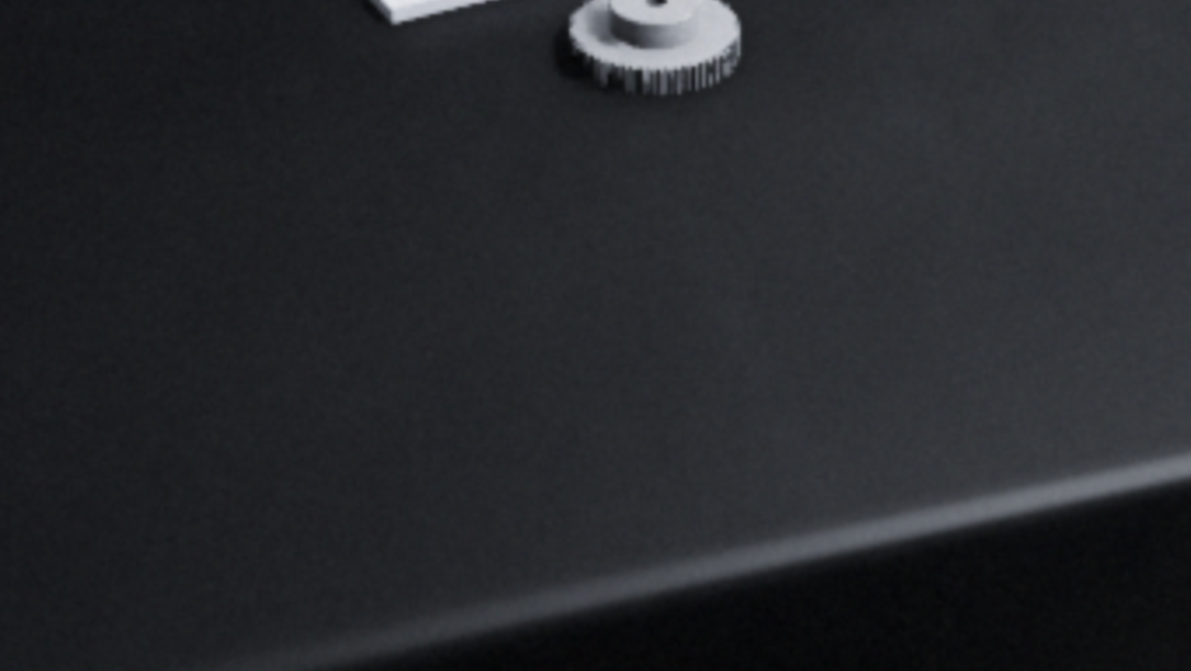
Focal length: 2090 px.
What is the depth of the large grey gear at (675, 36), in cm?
75.4
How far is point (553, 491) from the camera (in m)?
0.57
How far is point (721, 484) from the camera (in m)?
0.58
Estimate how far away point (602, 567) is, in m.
0.55
